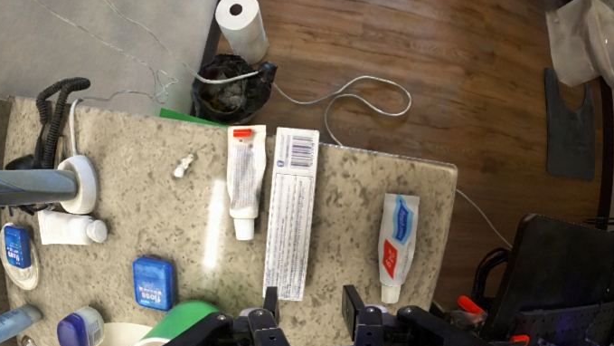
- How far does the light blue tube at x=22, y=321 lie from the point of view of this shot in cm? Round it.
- 21 centimeters.
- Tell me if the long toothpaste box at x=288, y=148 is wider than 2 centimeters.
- Yes.
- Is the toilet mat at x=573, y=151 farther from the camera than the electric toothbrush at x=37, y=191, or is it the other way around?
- The toilet mat.
